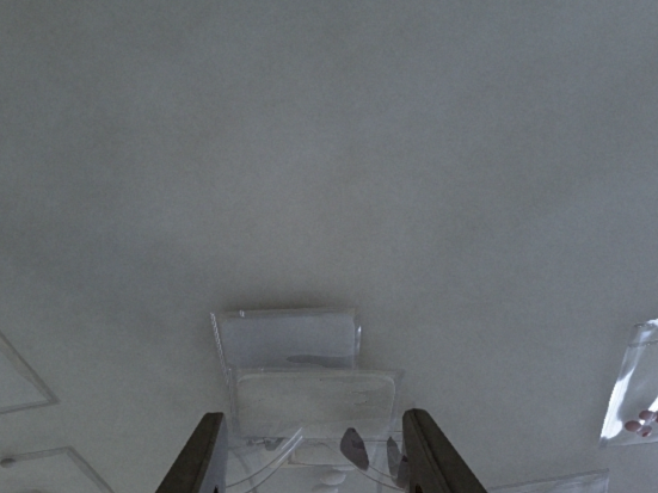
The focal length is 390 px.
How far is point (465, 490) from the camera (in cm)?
7.1
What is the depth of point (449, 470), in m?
0.075
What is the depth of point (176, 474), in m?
0.075
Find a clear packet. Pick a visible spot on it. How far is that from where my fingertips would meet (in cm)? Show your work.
Where the fingertips would meet: pixel (314, 424), depth ≈ 9.8 cm
Clear packet: pixel (387, 466), depth ≈ 9.3 cm
Ahead = object depth − fingertip depth = 9.3 − 9.8 = -0.5 cm
Right of the fingertips ≈ 1.7 cm
Down from the fingertips ≈ 0.7 cm
Total distance = √(ahead² + right² + down²) = √((-0.5)² + 1.7² + 0.7²) = 1.9 cm
